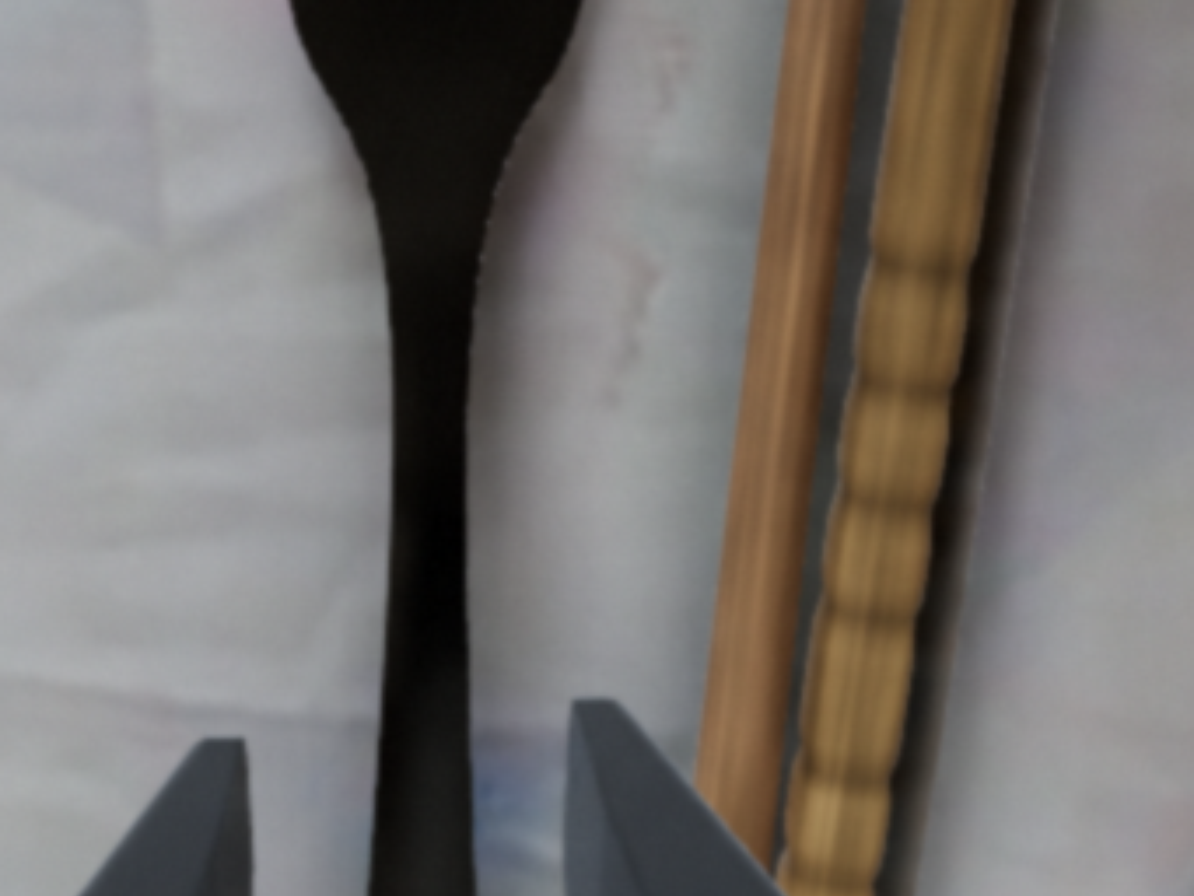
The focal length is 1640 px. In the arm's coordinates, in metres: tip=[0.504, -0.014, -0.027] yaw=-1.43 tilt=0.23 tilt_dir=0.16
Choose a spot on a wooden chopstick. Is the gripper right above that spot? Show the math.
Wooden chopstick: at (866, 547)
Going straight down, the gripper lands at: (407, 686)
Offset right in the image ≈ 0.035 m
Offset up in the image ≈ 0.009 m
Image right, in the arm's axes = (cos(yaw), sin(yaw)) = (cos(-1.43), sin(-1.43)) = (0.140, -0.990)
Image up, in the arm's axes = (-sin(yaw), cos(yaw)) = (0.990, 0.140)
Move = offset right × image right + offset up × image up = 0.035 × (0.140, -0.990) + 0.009 × (0.990, 0.140) = (0.014, -0.033) m
New position = tip + move = (0.504, -0.014) + (0.014, -0.033) = (0.518, -0.047) m
Distance to move = √(0.014² + (-0.033)²) = 0.036 m
Lined up (within 0.02 m)? 0.036 ≥ 0.02, so no
